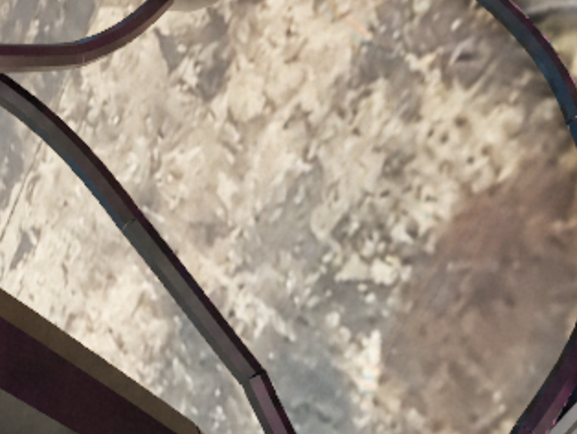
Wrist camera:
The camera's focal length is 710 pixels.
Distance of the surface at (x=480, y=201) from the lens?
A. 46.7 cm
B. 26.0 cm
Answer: B
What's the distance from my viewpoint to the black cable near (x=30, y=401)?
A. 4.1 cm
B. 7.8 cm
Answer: A
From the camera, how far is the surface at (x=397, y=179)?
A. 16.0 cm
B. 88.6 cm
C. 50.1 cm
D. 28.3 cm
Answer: D
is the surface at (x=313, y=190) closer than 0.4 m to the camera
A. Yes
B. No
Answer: A
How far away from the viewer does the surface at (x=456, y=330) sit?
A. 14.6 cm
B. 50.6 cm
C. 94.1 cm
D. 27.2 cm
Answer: D
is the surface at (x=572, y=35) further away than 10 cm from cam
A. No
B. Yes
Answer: B
